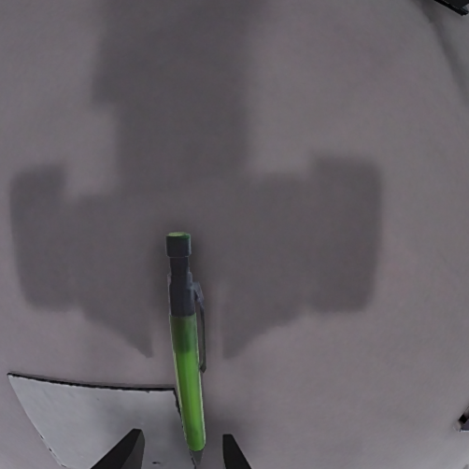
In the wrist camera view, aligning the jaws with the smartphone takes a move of 11 inches right and 4 inches down.
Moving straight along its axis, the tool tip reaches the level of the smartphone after 1 inch.
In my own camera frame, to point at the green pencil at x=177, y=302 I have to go up.
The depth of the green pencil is 4 inches.
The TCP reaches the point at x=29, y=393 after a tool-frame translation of 5 inches left, 1 inch down and 1 inch forward.
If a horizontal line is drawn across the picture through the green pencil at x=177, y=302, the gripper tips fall below it.
